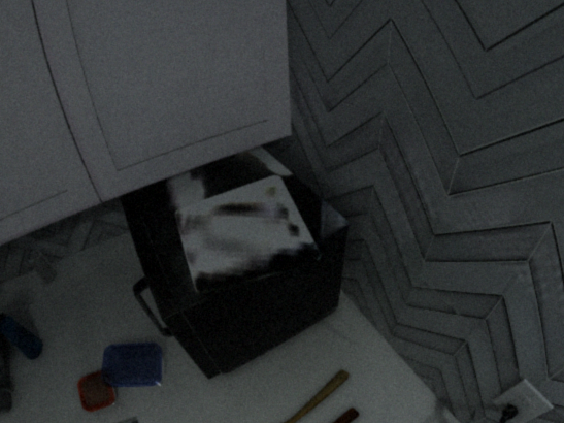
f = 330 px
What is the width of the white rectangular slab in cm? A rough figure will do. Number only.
21
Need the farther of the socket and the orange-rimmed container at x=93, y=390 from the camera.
orange-rimmed container
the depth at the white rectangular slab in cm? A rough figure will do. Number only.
58
